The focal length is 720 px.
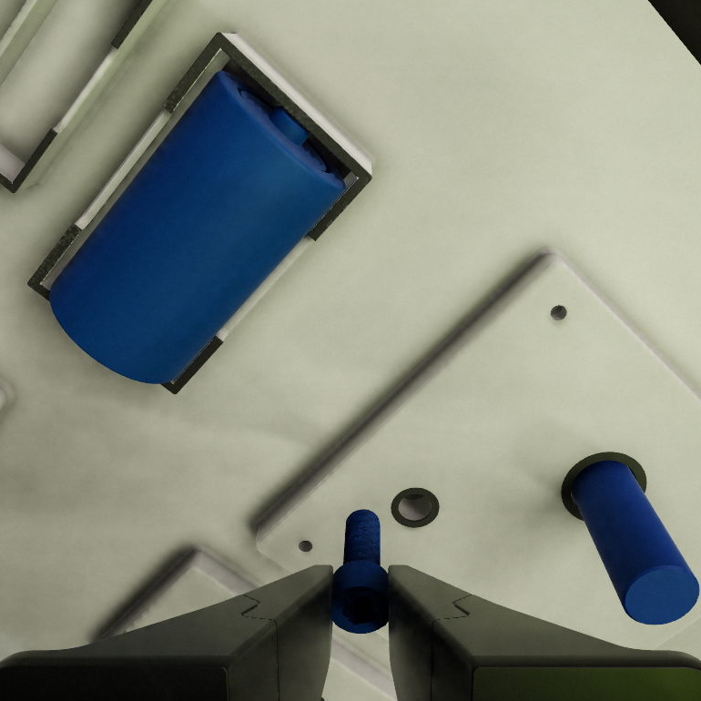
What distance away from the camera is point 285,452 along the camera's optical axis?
0.629 ft

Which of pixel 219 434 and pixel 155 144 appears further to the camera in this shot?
pixel 219 434

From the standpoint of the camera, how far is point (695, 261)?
16.9 centimetres

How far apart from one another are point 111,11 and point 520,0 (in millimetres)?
84

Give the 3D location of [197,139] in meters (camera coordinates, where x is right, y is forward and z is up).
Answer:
(-0.028, 0.132, 0.038)

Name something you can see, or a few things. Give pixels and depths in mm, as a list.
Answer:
- large blue cylinder (268, 176): 131 mm
- small blue bolt (358, 610): 146 mm

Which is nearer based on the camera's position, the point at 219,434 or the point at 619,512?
the point at 619,512

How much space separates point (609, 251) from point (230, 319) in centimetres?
9.0

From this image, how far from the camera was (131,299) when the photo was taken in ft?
0.462

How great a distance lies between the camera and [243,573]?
0.208 metres

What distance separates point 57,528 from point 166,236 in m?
0.109

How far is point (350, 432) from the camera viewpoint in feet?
0.620

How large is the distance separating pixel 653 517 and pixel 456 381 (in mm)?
54

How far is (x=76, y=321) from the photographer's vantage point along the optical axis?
144 millimetres

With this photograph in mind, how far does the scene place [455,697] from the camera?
0.083 m

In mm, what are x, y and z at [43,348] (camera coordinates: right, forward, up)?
(-77, 181, 0)

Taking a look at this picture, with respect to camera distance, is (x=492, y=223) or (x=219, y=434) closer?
(x=492, y=223)

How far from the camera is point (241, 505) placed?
0.199 metres
